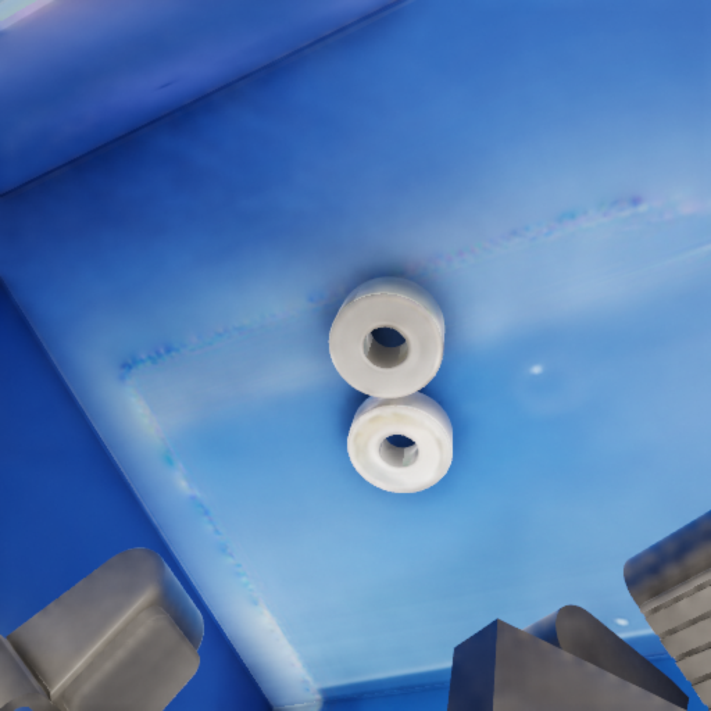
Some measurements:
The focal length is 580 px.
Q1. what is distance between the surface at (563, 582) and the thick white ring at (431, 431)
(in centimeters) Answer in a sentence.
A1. Between the surface at (563, 582) and the thick white ring at (431, 431), the distance is 9.5 cm.

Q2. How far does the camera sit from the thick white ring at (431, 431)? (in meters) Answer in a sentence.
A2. The camera sees the thick white ring at (431, 431) at a depth of 0.197 m.

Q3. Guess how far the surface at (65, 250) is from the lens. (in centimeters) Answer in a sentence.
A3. The surface at (65, 250) lies at roughly 20.6 cm from the camera.

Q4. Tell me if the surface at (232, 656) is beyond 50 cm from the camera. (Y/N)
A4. N

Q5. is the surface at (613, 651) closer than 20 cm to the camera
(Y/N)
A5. Y

